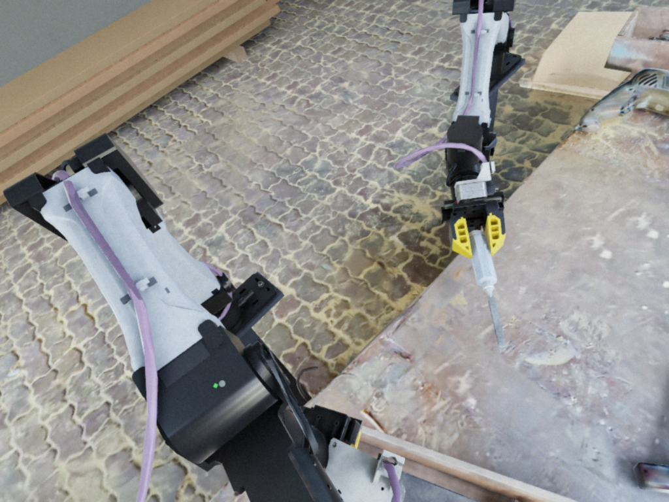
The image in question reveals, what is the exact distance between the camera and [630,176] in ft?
2.495

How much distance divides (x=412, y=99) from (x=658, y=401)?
2.066 m

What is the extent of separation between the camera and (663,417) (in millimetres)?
529

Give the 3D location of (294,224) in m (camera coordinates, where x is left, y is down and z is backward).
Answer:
(0.188, -0.126, -1.900)

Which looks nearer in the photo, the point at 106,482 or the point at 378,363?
the point at 378,363

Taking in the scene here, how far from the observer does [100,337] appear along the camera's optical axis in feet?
5.714

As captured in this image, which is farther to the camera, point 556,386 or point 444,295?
point 444,295

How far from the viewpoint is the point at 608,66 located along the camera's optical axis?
948 mm

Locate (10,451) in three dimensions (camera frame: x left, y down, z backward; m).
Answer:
(1.217, 0.754, -1.496)

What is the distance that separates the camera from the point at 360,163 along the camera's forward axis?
2052 millimetres

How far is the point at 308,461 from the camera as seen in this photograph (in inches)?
11.76

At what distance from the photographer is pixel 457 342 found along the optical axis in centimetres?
64.4

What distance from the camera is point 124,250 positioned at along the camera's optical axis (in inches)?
11.92

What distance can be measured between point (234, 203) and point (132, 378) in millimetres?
1894

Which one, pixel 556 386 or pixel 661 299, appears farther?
pixel 661 299

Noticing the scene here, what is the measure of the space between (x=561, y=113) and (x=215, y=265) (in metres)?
1.818

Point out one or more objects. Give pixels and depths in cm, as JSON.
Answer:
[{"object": "chisel", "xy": [479, 244], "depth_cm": 65.1}, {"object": "power drill", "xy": [654, 97], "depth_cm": 81.0}]

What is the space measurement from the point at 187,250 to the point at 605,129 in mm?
1730
